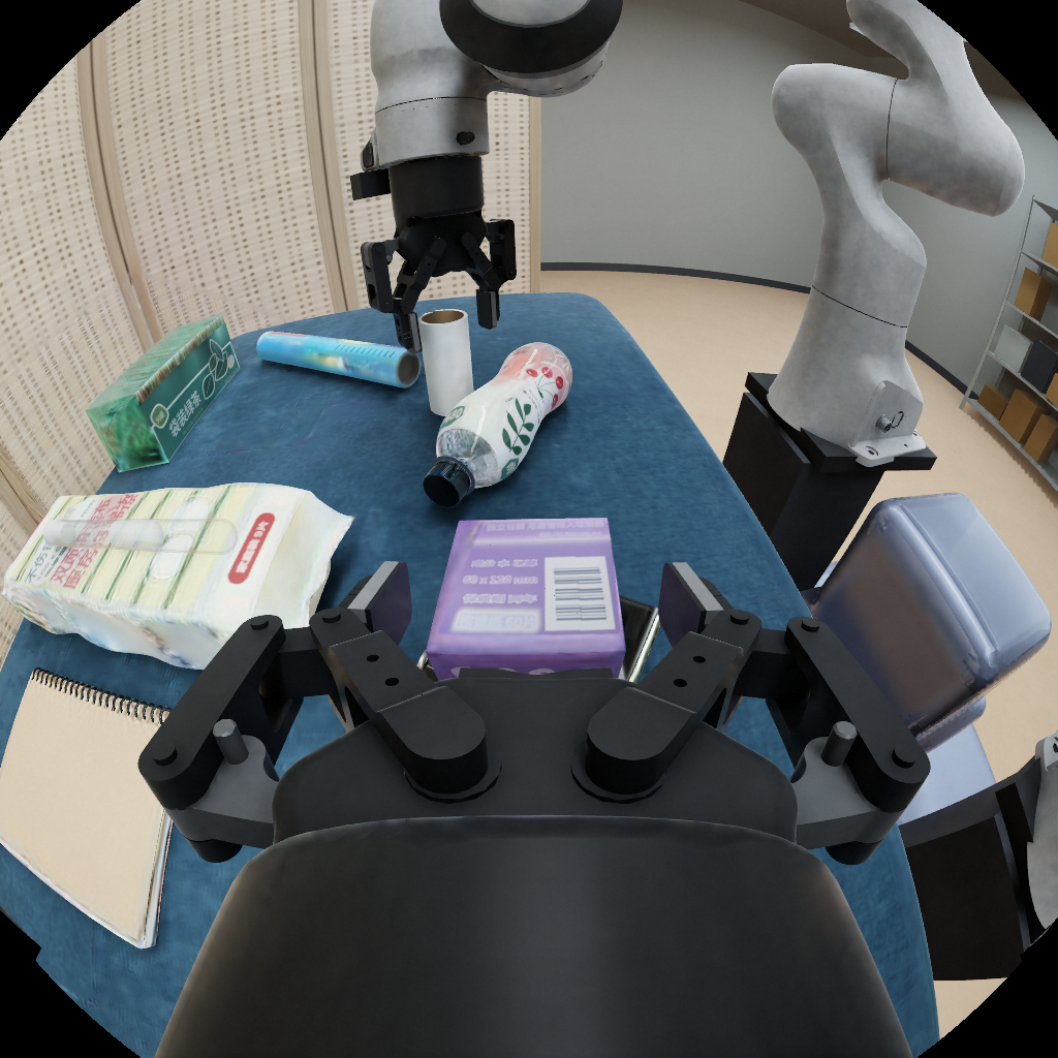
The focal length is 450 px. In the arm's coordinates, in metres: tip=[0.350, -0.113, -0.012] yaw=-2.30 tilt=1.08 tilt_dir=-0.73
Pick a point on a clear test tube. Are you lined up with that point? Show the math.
Clear test tube: pixel (71, 533)
Spot straight below the gripper: (535, 605)
Offset right in the image ≈ -0.323 m
Offset up in the image ≈ 0.041 m
Image right, in the arm's axes = (cos(yaw), sin(yaw)) = (cos(-2.30), sin(-2.30)) = (-0.666, -0.746)
Image up, in the arm's axes = (-sin(yaw), cos(yaw)) = (0.746, -0.666)
Move = offset right · image right + offset up · image up = -0.323 · (-0.666, -0.746) + 0.041 · (0.746, -0.666) = (0.246, 0.214) m
New position = tip + move = (0.350, -0.113) + (0.246, 0.214) = (0.596, 0.101) m
Length of the move = √(0.246² + 0.214²) = 0.326 m
Lined up (within 0.02 m)? 0.326 ≥ 0.02, so no
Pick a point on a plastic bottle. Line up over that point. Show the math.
Plastic bottle: pixel (508, 410)
Spot straight below the gripper: (535, 605)
Offset right in the image ≈ -0.018 m
Offset up in the image ≈ 0.194 m
Image right, in the arm's axes = (cos(yaw), sin(yaw)) = (cos(-2.30), sin(-2.30)) = (-0.666, -0.746)
Image up, in the arm's axes = (-sin(yaw), cos(yaw)) = (0.746, -0.666)
Move = offset right · image right + offset up · image up = -0.018 · (-0.666, -0.746) + 0.194 · (0.746, -0.666) = (0.157, -0.116) m
New position = tip + move = (0.350, -0.113) + (0.157, -0.116) = (0.507, -0.229) m
Length of the move = √(0.157² + (-0.116)²) = 0.195 m
Lined up before the move (within 0.02 m)? 0.195 ≥ 0.02, so no
